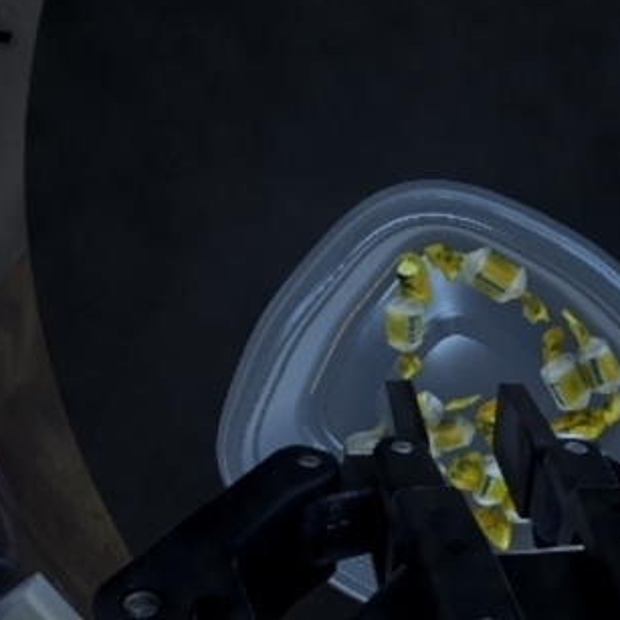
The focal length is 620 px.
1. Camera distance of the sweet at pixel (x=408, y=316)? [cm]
25.2 centimetres
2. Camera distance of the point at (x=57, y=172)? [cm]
29.4 centimetres
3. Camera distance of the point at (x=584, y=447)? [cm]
12.0 centimetres
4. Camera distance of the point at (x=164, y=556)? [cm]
8.6 centimetres
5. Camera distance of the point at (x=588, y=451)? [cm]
11.8 centimetres
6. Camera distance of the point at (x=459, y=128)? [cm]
24.1 centimetres
